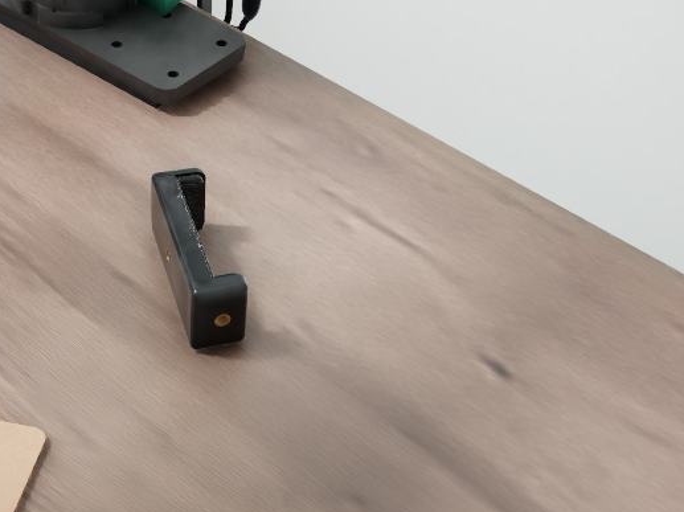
the spot at pixel (x=257, y=66) vs the black bracket seen at (x=188, y=274) farther:
the spot at pixel (x=257, y=66)
the spot at pixel (x=484, y=490) observed depth:
0.49 m
the spot at pixel (x=404, y=339) z-depth:
0.55 m
